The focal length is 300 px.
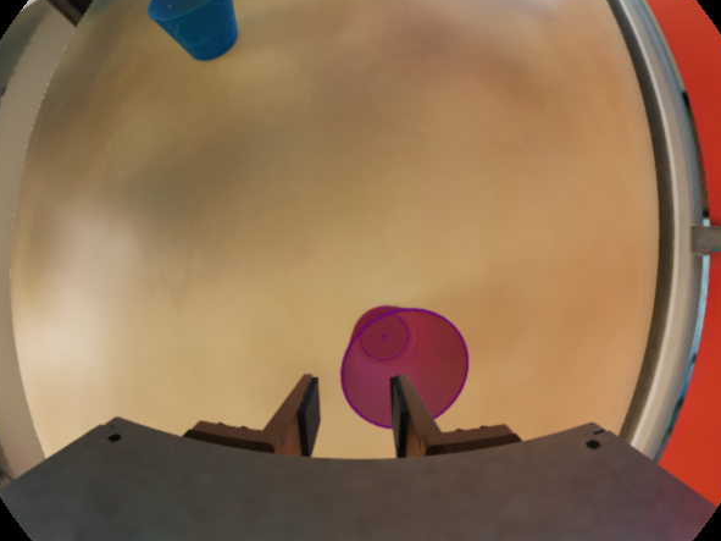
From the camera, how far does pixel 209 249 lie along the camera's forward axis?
22.3cm

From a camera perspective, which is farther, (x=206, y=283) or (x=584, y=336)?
(x=584, y=336)

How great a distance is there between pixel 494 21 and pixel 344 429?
0.472m

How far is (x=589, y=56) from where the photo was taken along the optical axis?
0.251m

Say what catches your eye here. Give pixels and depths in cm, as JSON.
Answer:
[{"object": "blue plastic cup", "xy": [193, 11], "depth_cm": 13.6}]

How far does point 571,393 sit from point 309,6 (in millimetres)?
517

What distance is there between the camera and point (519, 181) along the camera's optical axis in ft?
0.800

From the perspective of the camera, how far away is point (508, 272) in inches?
9.67

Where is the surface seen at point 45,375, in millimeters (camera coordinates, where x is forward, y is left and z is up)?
(205, 405, -136)

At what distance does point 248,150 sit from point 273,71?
83 mm

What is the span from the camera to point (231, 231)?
22.4 cm

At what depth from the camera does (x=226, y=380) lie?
8.97 inches

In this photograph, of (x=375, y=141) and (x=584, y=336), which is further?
(x=584, y=336)

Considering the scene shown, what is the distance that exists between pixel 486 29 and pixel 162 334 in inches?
18.19

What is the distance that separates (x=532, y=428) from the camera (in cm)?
25.7

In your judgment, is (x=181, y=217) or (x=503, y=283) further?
(x=503, y=283)

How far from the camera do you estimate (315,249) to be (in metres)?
0.230

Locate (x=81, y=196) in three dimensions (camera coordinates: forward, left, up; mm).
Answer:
(206, 296, 78)
